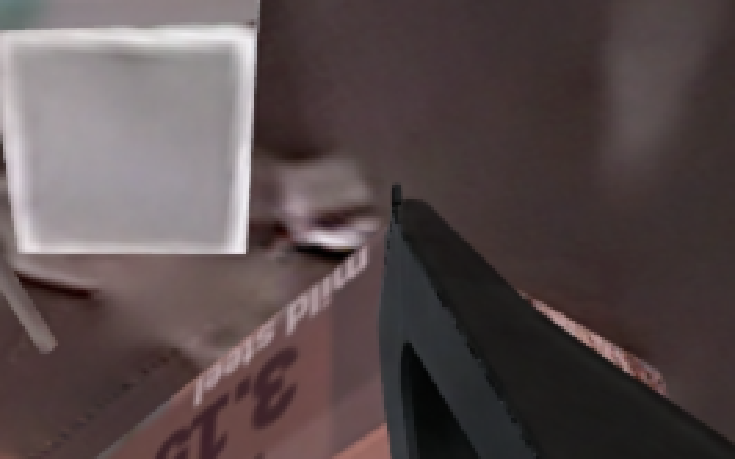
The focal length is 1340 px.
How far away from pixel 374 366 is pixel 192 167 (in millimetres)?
40

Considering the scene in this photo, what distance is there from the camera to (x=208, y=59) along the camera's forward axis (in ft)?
0.571

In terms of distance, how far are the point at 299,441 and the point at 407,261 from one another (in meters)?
0.069

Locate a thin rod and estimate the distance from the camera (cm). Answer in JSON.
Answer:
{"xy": [15, 291], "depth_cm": 22.3}

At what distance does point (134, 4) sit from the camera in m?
0.173

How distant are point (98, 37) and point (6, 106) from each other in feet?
0.058

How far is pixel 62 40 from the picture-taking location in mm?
170

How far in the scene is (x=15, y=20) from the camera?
0.557 feet

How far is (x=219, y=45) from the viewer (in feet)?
0.566

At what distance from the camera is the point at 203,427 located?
23.3cm

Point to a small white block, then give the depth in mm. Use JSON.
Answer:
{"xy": [147, 53], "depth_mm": 173}

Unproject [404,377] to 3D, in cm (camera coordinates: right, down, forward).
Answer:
(0.4, 1.6, 15.0)

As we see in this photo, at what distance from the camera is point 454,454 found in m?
0.149

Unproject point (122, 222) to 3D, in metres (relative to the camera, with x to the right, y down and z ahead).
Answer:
(-0.036, -0.001, 0.195)

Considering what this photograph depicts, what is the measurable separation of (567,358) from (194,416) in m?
0.128

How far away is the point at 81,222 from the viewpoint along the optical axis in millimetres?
194
